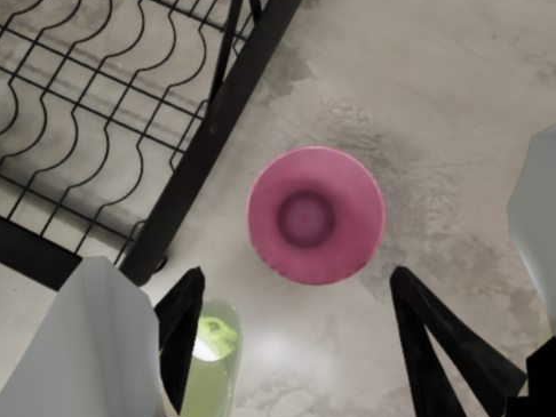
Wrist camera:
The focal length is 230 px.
Work out whether the surface at (x=230, y=33) or the opaque pink cup @ (x=323, y=208) is the more distant one.
The opaque pink cup @ (x=323, y=208).
Tell me the distance from the viewpoint to the surface at (x=215, y=14).
10.1 inches.
How far does the surface at (x=237, y=232) lie from the point of view of this shot?
9.3 inches.
The surface at (x=31, y=173) is how far from the camera?
10.1 inches.
How far off is the surface at (x=147, y=2) from the opaque pink cup @ (x=323, y=208)?
11.8 inches.
What distance separates the surface at (x=147, y=2) from the camera?
10.4 inches.
Tell me how far into the scene the surface at (x=307, y=345) sits, measured from the camera.
8.8 inches.
Report the depth value at the surface at (x=445, y=37).
9.4 inches.
